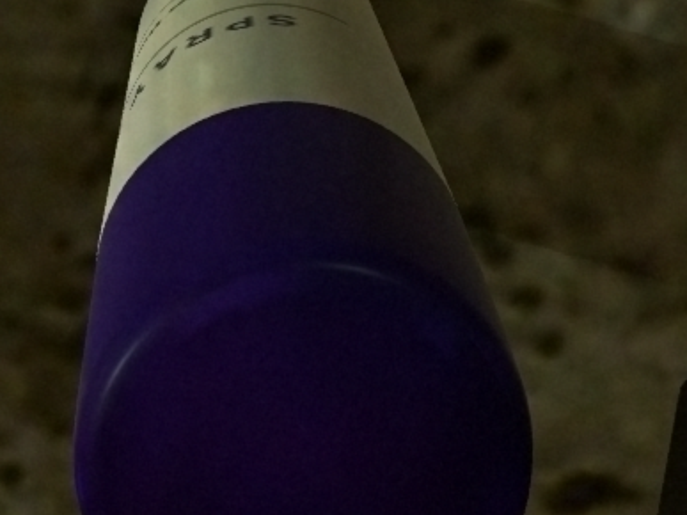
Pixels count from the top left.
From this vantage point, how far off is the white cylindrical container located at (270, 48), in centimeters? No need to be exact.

15 cm

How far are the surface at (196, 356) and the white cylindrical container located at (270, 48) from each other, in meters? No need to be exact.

0.05 m

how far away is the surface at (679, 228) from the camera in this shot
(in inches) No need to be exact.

9 in

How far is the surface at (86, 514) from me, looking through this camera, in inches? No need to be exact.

4 in

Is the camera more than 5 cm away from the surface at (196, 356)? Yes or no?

Yes

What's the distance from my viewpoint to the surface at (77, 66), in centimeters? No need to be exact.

22 cm

